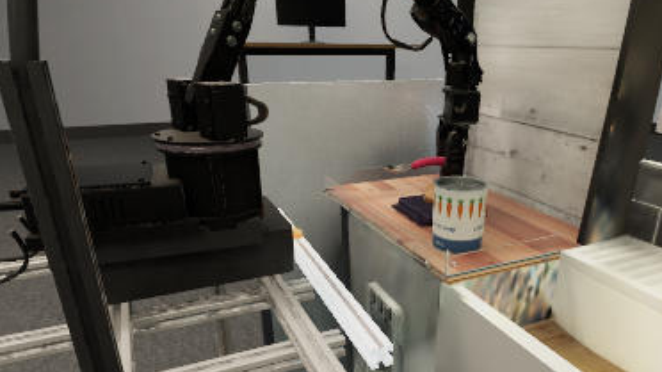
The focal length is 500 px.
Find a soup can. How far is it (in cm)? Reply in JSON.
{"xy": [454, 235], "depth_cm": 57.9}
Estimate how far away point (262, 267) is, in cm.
51.7
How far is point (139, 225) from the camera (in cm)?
43.9
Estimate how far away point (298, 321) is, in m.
0.452
